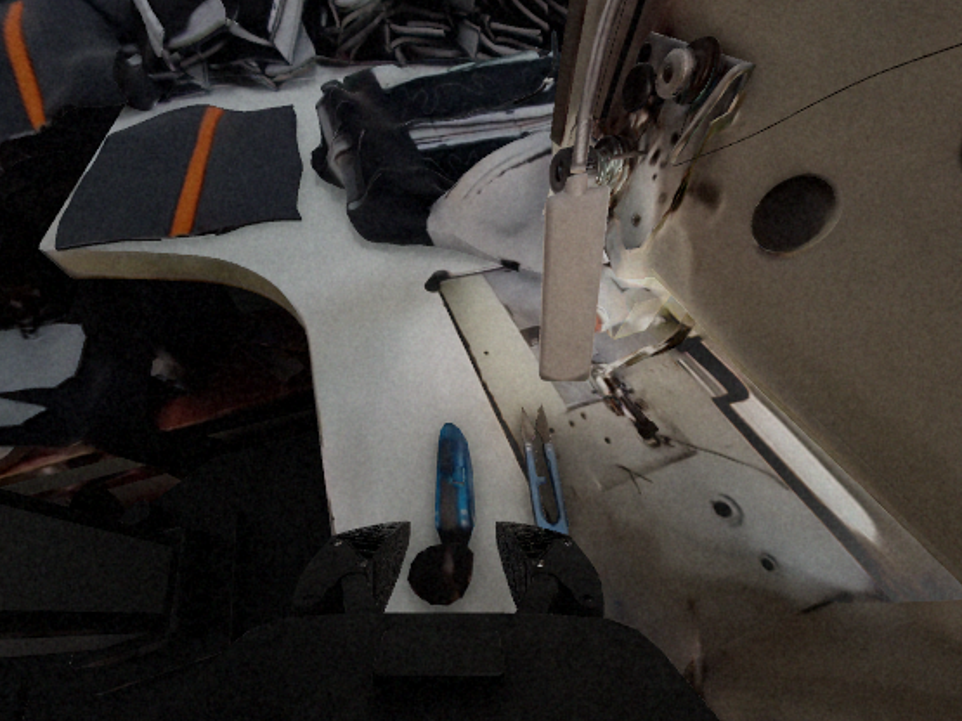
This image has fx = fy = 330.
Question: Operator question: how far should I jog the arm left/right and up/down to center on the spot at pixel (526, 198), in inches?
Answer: 3.1 inches to the right, then 11.9 inches up.

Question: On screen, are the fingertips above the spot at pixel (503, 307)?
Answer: No.

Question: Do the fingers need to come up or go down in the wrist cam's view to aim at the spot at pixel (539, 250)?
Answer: Up.

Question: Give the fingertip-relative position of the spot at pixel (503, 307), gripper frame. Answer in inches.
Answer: 2.0 inches to the right, then 6.9 inches up, then 5.5 inches forward.

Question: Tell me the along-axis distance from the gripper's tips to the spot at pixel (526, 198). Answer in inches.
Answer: 6.4 inches.

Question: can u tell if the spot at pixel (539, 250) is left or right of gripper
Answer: Right.

